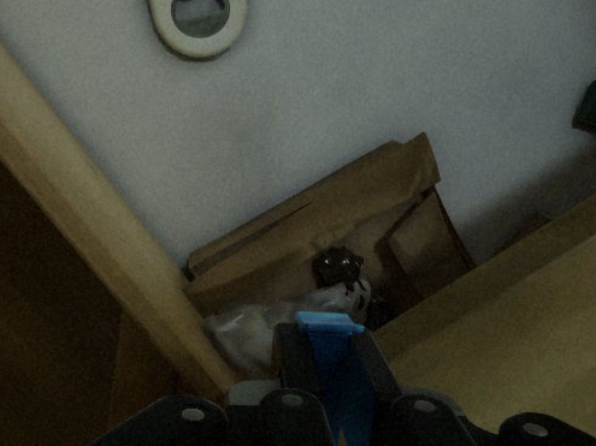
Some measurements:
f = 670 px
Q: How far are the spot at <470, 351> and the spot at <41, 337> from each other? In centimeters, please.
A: 106.4
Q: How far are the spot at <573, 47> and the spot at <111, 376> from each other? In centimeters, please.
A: 101.4
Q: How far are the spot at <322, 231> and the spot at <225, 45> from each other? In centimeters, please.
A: 11.5
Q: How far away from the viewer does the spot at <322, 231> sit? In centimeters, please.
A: 37.9
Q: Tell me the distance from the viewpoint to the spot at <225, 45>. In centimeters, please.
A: 36.1
